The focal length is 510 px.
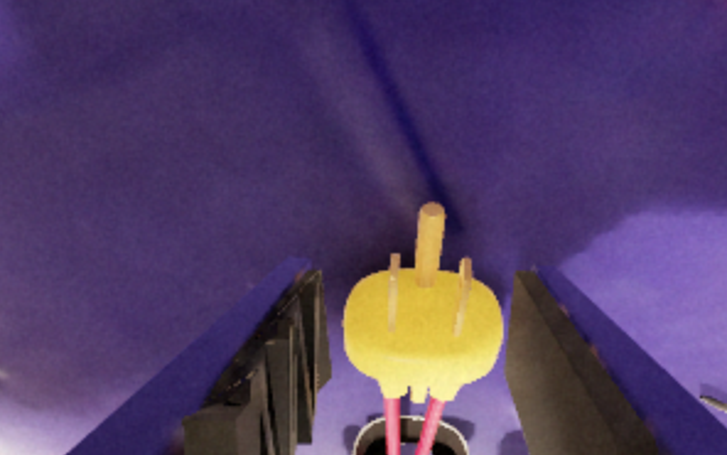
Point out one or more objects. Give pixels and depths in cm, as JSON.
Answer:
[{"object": "yellow plug", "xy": [401, 335], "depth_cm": 9.7}]

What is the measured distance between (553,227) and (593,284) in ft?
0.066

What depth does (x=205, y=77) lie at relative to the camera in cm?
9.1

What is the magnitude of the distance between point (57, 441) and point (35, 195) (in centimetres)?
12.0

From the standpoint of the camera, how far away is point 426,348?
0.095 metres

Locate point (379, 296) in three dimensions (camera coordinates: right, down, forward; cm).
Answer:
(0.4, 1.5, 10.5)

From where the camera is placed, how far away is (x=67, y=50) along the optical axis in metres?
0.092

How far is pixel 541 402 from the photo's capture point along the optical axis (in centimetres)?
5.9

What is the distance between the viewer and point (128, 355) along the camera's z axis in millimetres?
146

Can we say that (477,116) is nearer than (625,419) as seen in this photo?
No

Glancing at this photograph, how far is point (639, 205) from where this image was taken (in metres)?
0.097

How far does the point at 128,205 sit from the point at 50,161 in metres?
0.015

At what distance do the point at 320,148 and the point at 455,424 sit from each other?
10.4 centimetres

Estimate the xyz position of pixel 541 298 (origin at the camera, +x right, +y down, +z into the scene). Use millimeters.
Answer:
(25, 10, 67)

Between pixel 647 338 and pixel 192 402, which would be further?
pixel 647 338

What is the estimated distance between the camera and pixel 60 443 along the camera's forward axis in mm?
187

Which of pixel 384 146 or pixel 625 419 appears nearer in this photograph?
pixel 625 419

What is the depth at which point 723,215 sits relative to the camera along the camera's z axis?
9.6cm
